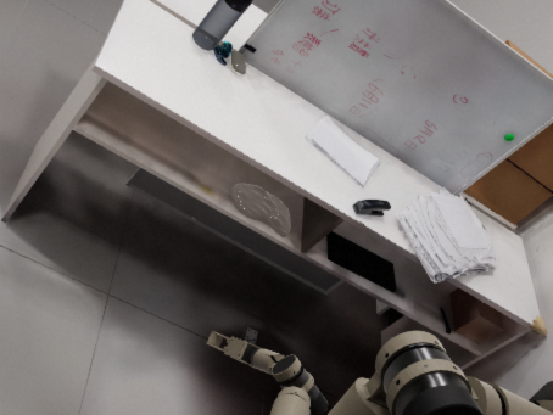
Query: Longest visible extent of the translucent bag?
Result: about 0.21 m
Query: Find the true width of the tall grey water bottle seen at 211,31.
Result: about 0.08 m
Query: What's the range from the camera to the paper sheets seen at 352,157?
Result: about 2.34 m
